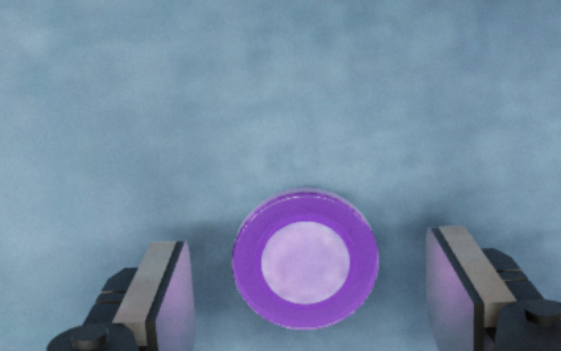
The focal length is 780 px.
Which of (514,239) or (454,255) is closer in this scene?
(454,255)

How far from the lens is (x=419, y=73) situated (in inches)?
6.10

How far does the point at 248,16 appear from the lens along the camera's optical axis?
15.2cm

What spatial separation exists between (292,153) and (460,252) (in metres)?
0.041

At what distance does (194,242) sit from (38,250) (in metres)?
0.033

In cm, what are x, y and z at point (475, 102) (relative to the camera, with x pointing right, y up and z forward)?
(3.9, 1.5, 15.7)

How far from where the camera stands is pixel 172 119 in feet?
0.518

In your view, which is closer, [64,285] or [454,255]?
[454,255]

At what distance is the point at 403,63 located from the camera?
0.155m

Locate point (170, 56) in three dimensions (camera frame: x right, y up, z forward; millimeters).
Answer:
(-22, 24, 154)

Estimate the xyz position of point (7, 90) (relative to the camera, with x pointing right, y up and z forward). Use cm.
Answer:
(-5.4, 1.7, 15.6)

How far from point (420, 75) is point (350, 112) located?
1.6 cm

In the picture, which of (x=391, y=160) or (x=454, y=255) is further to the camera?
(x=391, y=160)

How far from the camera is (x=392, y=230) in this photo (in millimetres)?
164

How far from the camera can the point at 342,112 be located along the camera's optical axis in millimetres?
157

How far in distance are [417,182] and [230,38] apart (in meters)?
0.048

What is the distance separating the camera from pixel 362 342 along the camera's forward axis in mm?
172

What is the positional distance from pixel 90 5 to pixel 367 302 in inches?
3.30

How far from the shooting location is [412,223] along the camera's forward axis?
16.4cm

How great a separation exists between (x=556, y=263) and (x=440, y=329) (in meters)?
0.037

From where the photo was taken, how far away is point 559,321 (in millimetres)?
109
